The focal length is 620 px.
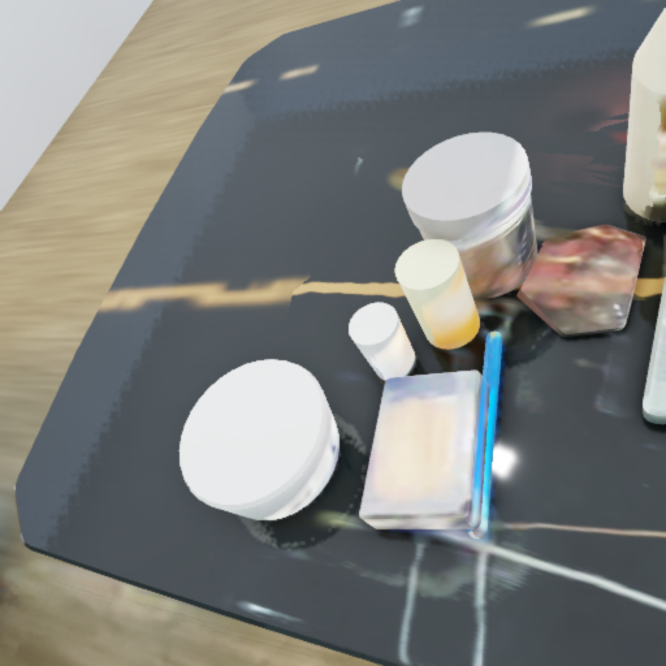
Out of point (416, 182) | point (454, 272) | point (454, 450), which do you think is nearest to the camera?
point (454, 450)

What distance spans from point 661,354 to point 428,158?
21.4 centimetres

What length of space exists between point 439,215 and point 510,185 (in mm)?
51

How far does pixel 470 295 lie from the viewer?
0.455 m

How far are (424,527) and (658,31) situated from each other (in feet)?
1.086

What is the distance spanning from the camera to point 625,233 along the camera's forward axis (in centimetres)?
46.3

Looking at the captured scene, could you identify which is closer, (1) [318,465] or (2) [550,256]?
(1) [318,465]

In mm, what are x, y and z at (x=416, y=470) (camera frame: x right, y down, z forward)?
(54, 89, 403)

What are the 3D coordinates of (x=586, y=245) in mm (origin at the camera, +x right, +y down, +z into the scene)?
(190, -66, 467)

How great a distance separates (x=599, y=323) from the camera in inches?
17.13

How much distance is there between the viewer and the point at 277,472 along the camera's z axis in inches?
16.47

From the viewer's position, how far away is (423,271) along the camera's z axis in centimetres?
43.0

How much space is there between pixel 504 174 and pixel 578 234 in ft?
0.303

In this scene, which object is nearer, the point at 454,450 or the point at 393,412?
the point at 454,450

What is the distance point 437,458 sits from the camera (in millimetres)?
400

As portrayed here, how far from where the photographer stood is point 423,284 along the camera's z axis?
426 millimetres

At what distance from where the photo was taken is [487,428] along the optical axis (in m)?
0.417
